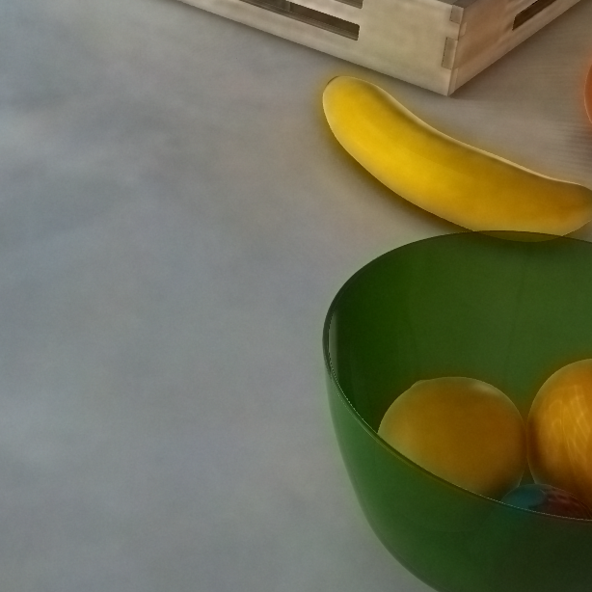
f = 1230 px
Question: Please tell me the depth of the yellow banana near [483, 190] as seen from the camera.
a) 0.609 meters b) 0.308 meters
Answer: a

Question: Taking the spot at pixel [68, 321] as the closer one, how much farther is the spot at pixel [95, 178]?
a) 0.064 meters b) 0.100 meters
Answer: b

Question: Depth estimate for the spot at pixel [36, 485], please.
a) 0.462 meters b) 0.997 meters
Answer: a

